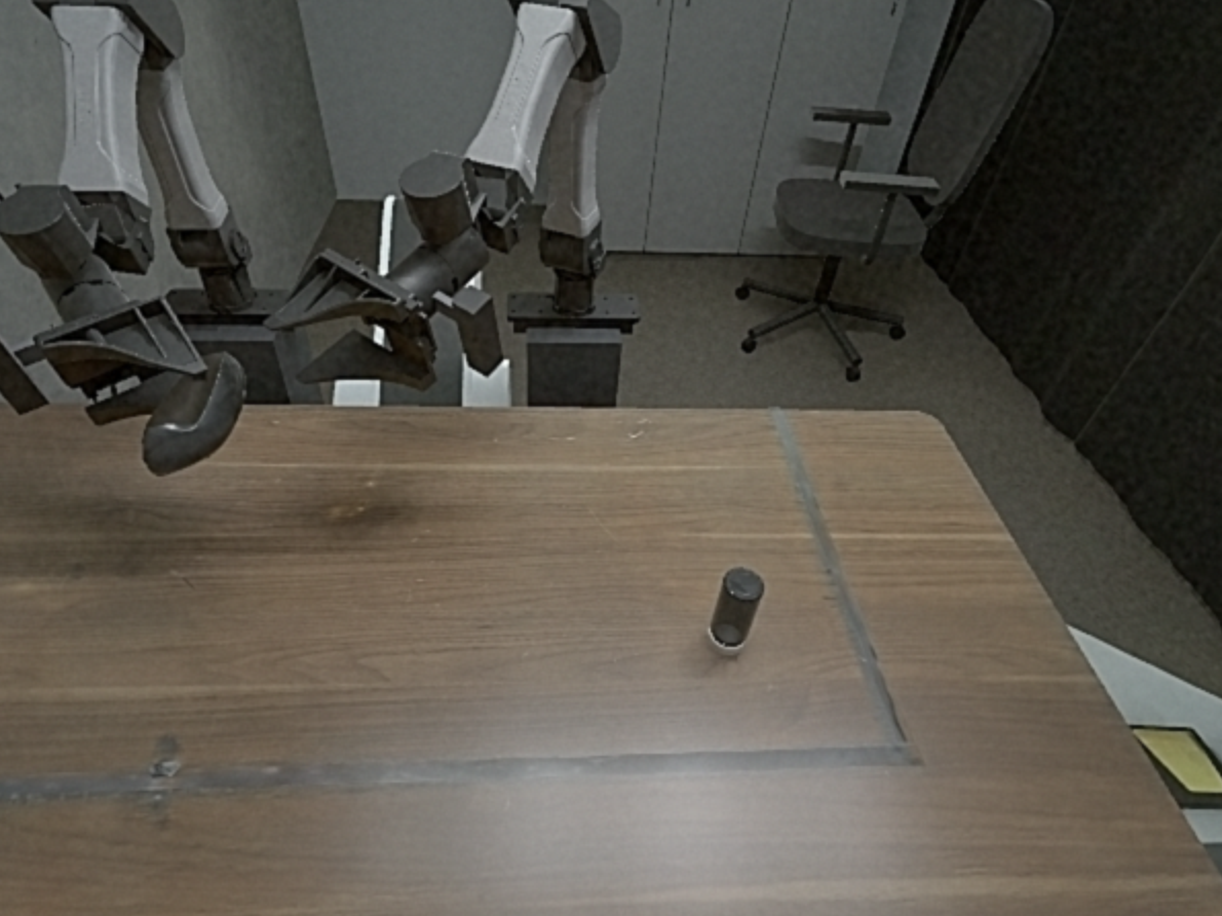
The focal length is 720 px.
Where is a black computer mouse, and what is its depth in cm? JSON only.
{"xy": [214, 411], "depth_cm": 60.5}
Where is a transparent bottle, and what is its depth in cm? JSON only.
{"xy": [736, 582], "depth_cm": 63.5}
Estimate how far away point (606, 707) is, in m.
0.64
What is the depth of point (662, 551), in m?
0.77
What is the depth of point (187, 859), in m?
0.53
